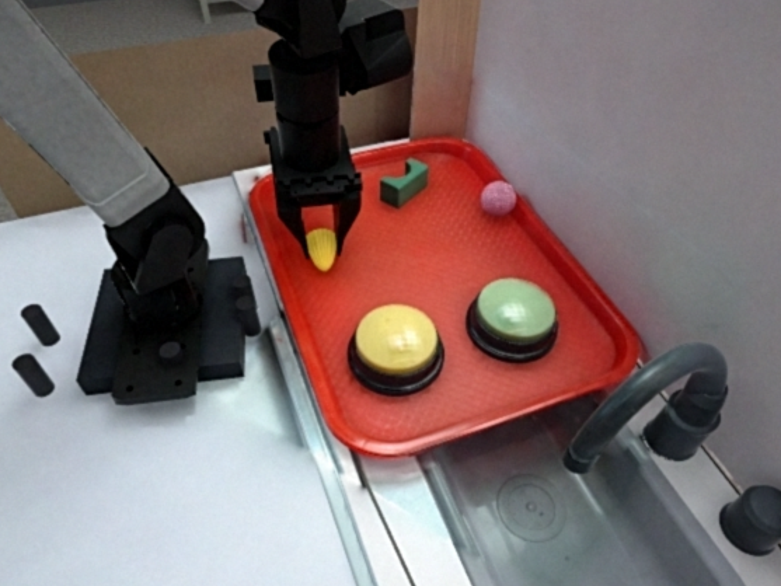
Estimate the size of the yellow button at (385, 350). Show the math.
True span ~ 8.9 cm
Endpoints: (346, 350), (444, 350)
Span in the image = 444 - 346 = 98 px
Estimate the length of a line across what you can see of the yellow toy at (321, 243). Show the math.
True span ~ 4.5 cm
Endpoints: (319, 228), (326, 270)
Span in the image = sqrt((326 - 319)**2 + (270 - 228)**2) = 43 px
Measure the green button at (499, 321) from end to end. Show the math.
True span ~ 8.6 cm
Endpoints: (465, 321), (558, 321)
Span in the image = 558 - 465 = 93 px
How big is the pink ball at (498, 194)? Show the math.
True span ~ 4.1 cm
Endpoints: (498, 181), (498, 217)
Span in the image = 217 - 181 = 36 px
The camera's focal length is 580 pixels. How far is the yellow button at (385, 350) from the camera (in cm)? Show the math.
Depth = focal length * true span / span in the image = 580 * 8.9 / 98 = 52.7 cm
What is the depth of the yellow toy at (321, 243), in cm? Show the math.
Depth = focal length * true span / span in the image = 580 * 4.5 / 43 = 60.7 cm
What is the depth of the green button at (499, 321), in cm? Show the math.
Depth = focal length * true span / span in the image = 580 * 8.6 / 93 = 53.6 cm
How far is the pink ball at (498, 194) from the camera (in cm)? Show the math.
Depth = focal length * true span / span in the image = 580 * 4.1 / 36 = 66.1 cm
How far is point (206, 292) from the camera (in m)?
0.578
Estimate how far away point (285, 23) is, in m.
0.450
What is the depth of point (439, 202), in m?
0.693
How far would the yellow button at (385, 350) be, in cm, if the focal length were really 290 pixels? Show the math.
Depth = focal length * true span / span in the image = 290 * 8.9 / 98 = 26.3 cm
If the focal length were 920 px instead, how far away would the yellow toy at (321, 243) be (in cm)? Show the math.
Depth = focal length * true span / span in the image = 920 * 4.5 / 43 = 96.3 cm
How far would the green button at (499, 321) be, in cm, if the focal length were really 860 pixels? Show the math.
Depth = focal length * true span / span in the image = 860 * 8.6 / 93 = 79.5 cm
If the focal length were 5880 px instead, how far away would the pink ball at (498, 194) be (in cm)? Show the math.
Depth = focal length * true span / span in the image = 5880 * 4.1 / 36 = 669.7 cm
